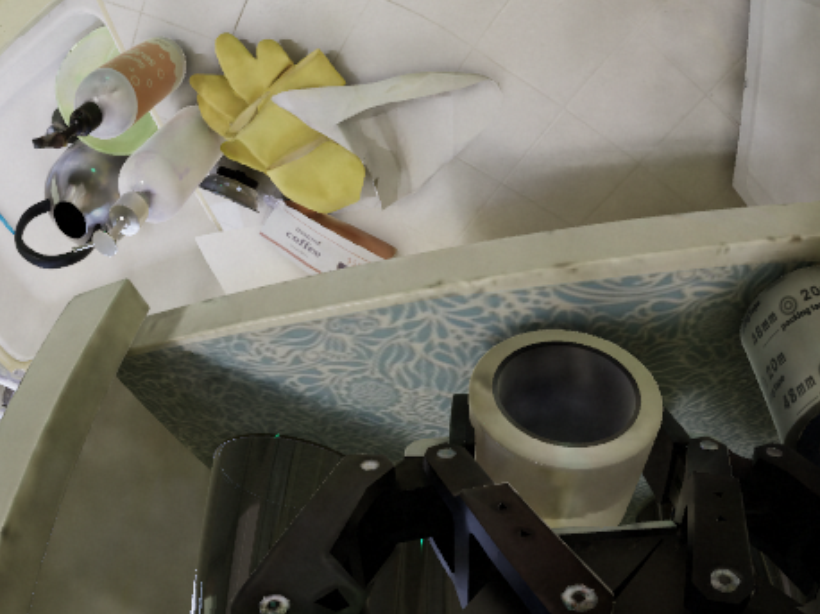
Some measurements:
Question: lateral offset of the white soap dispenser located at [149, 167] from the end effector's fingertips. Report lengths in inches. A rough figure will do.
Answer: Left: 12 inches.

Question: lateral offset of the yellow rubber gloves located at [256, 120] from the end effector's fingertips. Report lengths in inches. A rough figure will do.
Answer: Left: 9 inches.

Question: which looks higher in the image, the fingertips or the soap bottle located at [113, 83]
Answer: The soap bottle located at [113, 83].

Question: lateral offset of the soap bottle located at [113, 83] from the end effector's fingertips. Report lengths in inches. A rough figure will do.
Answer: Left: 13 inches.

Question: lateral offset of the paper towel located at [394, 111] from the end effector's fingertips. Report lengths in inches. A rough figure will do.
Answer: Left: 4 inches.

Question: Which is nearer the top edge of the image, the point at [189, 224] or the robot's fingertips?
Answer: The point at [189, 224].

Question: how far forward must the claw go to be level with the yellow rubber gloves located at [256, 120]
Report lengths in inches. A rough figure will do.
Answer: 12 inches.

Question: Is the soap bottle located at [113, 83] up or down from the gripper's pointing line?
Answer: Up.

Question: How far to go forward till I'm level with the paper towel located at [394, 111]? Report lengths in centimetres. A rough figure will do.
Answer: 35 centimetres.

